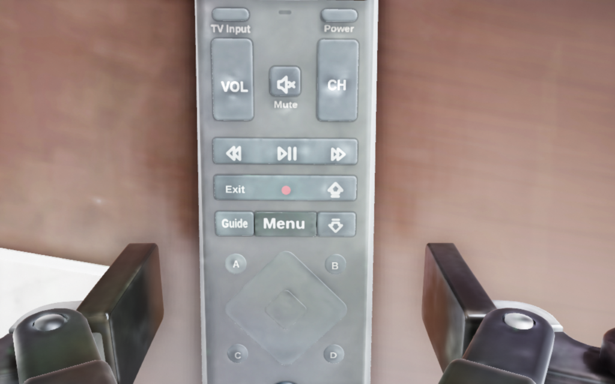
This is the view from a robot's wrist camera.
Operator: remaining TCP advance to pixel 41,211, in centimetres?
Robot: 1.5 centimetres
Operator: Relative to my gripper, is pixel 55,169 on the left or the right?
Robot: left
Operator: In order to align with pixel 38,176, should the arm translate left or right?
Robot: left
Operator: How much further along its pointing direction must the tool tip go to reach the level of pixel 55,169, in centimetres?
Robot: 1.6 centimetres
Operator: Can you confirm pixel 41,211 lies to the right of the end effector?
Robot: no
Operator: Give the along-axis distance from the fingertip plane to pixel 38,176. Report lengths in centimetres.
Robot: 1.5 centimetres
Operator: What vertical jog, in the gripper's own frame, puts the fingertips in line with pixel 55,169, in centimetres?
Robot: 2.3 centimetres up
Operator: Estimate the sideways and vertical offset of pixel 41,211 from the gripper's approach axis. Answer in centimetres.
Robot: 7.3 centimetres left; 1.0 centimetres up
